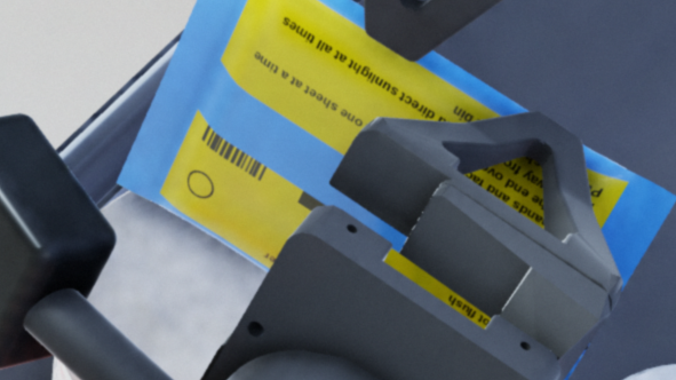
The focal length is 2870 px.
Query: I need to know: is the point at (565,286) nearer the camera than the point at (232,10) is?
A. No B. Yes
Result: B
Query: What's the distance to the point at (15,316) from the camera position?
A. 38.4 in B. 16.1 in C. 10.4 in D. 24.9 in
Result: D
Query: Calculate the distance from the point at (411,100) to the point at (15,316).
A. 8.5 in B. 2.7 in C. 4.8 in
Result: C
Query: What is the true 3D distance from the point at (407,185) to the point at (232,10)?
A. 15.0 in B. 6.3 in C. 4.1 in D. 9.7 in
Result: C
Query: How far into the scene is the point at (407,185), counting from the camera?
A. 11.3 in B. 16.7 in C. 24.9 in D. 7.6 in
Result: C
Query: How far does the point at (25,153) lie from the point of view of this shot?
A. 48.7 in B. 25.1 in C. 13.0 in
Result: B
